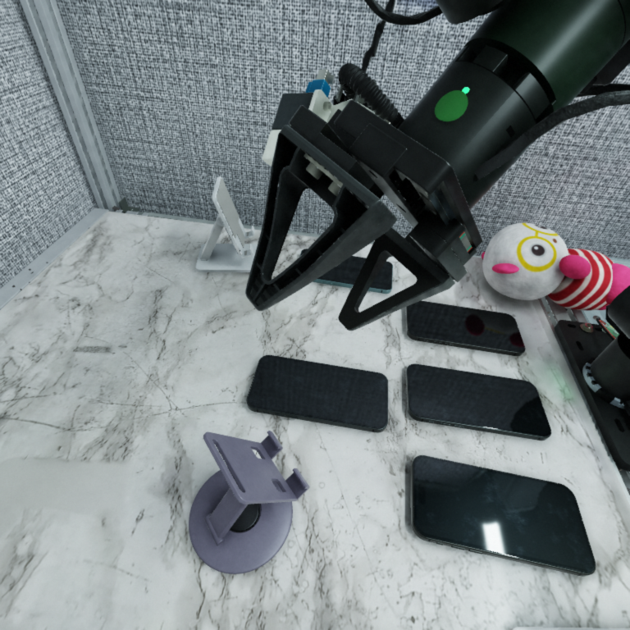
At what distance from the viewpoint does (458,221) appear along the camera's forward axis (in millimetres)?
188

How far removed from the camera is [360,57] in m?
0.501

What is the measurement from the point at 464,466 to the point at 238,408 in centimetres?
22.7

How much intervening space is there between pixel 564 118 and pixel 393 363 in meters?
0.319

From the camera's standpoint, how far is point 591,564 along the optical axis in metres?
0.293

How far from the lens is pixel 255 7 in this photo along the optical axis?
0.477 metres

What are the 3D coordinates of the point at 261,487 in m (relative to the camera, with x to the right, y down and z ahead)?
(-0.037, 0.118, 0.252)

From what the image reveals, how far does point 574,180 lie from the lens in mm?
578

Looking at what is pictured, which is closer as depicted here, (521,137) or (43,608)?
(521,137)

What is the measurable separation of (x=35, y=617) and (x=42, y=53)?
65.3cm

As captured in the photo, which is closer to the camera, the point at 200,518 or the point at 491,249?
the point at 200,518

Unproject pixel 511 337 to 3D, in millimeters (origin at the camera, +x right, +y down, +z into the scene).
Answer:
(249, 29, 468)

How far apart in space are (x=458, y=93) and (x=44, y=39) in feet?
2.030

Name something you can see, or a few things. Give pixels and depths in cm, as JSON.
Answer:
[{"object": "purple round phone stand", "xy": [261, 501], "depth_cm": 23.9}, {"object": "white phone stand", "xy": [235, 261], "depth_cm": 54.7}, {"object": "black phone", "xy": [333, 383], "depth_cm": 40.0}, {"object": "plush toy", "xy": [526, 258], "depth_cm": 47.8}]

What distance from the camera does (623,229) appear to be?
62.1cm

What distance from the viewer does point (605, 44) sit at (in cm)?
15.6

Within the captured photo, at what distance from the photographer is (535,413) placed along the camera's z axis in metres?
0.390

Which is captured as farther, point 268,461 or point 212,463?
point 212,463
